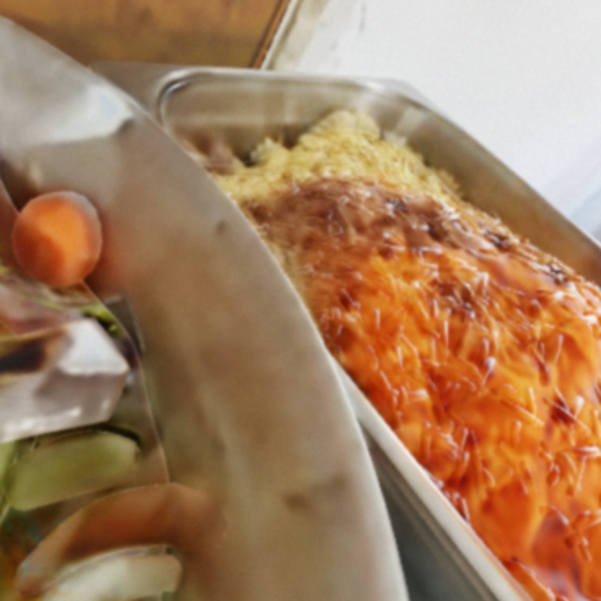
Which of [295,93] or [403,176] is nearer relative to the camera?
[295,93]

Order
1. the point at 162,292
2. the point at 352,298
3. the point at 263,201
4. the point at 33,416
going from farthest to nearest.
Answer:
1. the point at 263,201
2. the point at 352,298
3. the point at 162,292
4. the point at 33,416

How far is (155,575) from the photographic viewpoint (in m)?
0.17

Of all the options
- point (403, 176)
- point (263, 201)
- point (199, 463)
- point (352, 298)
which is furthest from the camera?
point (403, 176)

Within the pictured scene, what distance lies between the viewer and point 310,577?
0.15 metres

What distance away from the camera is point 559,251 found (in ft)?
1.29

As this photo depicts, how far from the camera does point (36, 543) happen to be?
0.16 m

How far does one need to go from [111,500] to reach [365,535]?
74 millimetres

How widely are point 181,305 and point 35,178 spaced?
0.280 ft

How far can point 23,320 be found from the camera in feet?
0.63

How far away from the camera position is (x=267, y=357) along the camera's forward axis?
0.18 metres

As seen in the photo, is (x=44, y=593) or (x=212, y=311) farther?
(x=212, y=311)

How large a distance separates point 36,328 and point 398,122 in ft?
1.03

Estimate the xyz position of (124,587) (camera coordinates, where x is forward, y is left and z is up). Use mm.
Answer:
(166, 49, -79)

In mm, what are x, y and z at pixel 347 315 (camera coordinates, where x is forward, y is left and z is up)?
(235, -18, -5)

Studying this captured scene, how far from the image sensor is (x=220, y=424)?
0.19m

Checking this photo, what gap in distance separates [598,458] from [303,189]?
0.564ft

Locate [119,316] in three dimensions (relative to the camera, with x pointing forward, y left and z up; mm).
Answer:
(214, 69, -6)

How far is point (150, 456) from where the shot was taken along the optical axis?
0.621 feet

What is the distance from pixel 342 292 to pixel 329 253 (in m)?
0.03

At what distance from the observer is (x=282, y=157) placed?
37.2 centimetres

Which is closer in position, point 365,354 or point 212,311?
point 212,311

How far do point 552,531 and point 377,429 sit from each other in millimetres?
85
